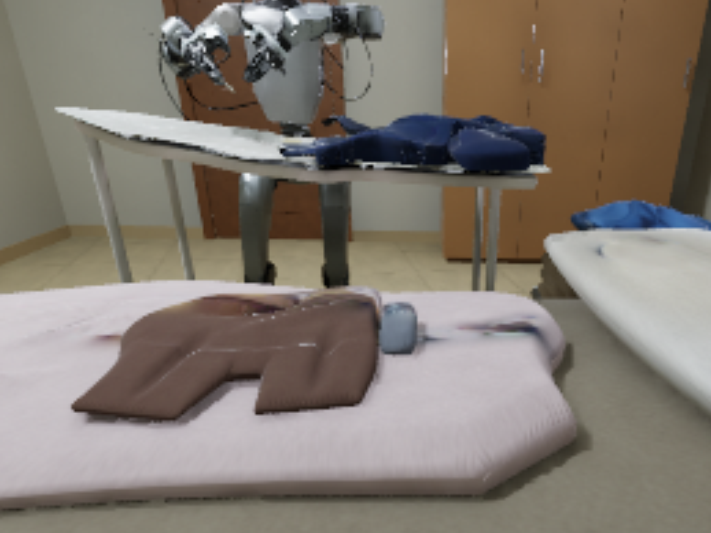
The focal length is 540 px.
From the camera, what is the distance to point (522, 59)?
2835 millimetres

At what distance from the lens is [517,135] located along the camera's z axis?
1.170 meters

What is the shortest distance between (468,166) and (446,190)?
2.085 meters

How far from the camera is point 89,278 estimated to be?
3.111 m

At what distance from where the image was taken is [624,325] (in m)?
0.717

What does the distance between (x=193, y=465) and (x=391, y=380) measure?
0.238 metres

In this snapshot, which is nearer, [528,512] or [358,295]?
[528,512]

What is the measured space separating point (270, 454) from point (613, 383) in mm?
468

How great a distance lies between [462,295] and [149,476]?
619 mm

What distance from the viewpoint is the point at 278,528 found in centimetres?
48.0

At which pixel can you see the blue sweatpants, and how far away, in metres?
(377, 144), 1.174 metres

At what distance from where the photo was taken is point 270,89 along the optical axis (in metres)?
1.762

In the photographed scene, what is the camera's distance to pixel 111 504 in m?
0.539

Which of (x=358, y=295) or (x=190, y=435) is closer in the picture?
(x=190, y=435)

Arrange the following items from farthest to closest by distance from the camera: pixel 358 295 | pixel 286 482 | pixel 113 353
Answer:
pixel 358 295, pixel 113 353, pixel 286 482

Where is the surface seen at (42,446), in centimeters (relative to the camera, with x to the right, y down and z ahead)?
(-29.9, 19.0, 59.7)

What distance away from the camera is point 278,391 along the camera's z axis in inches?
24.82

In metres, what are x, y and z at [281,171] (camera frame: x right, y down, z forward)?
(-0.123, -0.172, 1.212)

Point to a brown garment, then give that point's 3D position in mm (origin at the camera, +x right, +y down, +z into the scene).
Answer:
(306, 344), at (-53, 111, 732)
